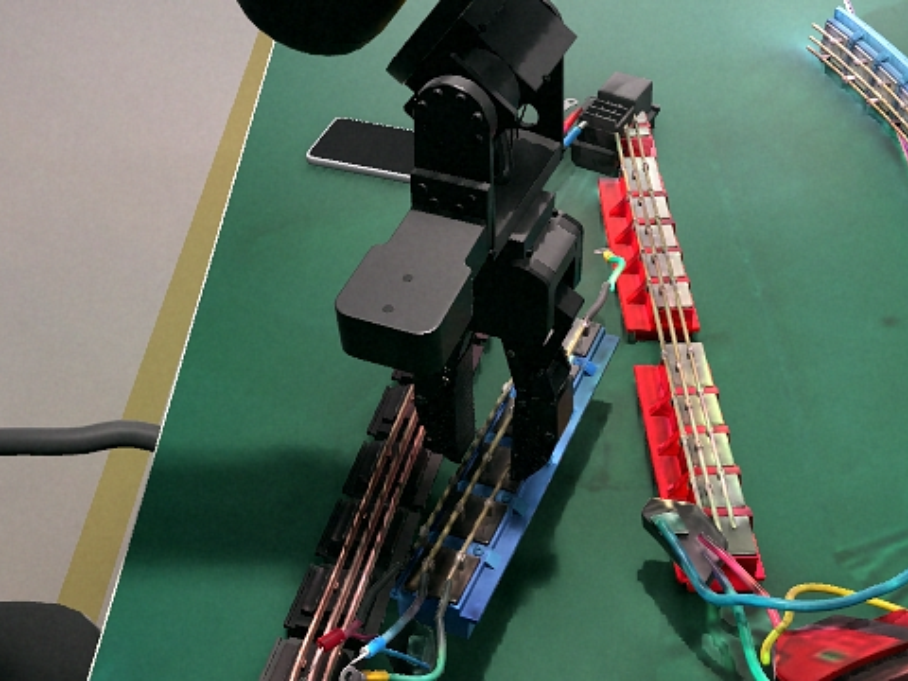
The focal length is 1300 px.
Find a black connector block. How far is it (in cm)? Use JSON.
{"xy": [632, 97], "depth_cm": 112.7}
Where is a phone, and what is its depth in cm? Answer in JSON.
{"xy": [358, 139], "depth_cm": 115.6}
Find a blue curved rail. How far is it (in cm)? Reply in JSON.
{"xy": [865, 63], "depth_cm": 120.9}
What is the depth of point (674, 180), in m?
1.123
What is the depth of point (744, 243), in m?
1.055
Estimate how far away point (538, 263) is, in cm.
63.7
